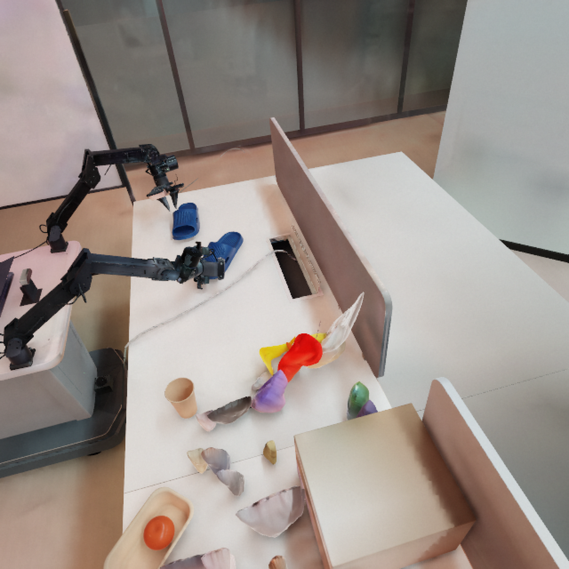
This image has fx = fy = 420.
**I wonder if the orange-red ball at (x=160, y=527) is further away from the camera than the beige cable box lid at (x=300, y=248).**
no

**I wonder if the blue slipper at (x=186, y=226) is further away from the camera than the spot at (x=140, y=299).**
yes

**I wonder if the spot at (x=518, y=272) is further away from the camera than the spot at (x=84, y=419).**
no

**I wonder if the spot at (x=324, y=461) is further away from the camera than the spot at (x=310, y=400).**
no

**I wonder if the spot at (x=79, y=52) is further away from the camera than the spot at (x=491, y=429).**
yes

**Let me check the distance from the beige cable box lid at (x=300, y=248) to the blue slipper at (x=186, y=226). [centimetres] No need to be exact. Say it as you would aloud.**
fifty-three centimetres

